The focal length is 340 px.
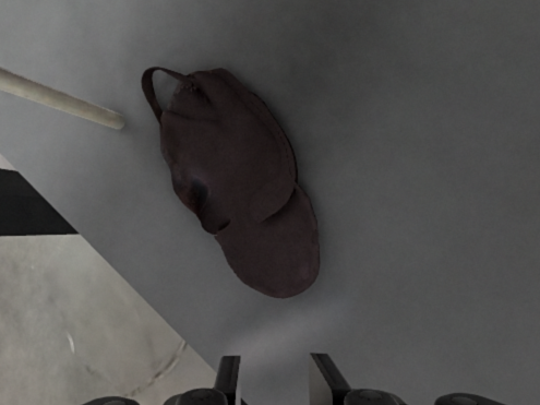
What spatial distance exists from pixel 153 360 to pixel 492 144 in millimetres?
1314

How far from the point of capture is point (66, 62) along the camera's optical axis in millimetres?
505

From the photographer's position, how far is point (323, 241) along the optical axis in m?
0.376

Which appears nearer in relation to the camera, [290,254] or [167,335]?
[290,254]

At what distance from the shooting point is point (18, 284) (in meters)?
1.503

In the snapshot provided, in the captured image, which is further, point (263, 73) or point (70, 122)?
point (70, 122)

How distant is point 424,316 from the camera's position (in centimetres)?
34.3

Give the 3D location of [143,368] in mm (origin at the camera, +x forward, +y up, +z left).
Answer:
(1282, -634, 486)

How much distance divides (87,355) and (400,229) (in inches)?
57.72

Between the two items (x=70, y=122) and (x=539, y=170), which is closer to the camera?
(x=539, y=170)

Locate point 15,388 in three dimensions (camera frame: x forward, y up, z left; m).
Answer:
(1.470, -0.830, 1.139)

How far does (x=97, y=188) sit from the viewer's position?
0.472m

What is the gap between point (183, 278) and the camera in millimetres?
423

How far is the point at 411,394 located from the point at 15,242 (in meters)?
1.764

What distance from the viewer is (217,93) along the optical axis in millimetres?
398

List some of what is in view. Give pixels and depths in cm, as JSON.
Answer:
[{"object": "dark baseball cap", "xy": [237, 139], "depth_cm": 38.9}]

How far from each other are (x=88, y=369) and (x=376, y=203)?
1.475 meters

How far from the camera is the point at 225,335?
0.402 meters
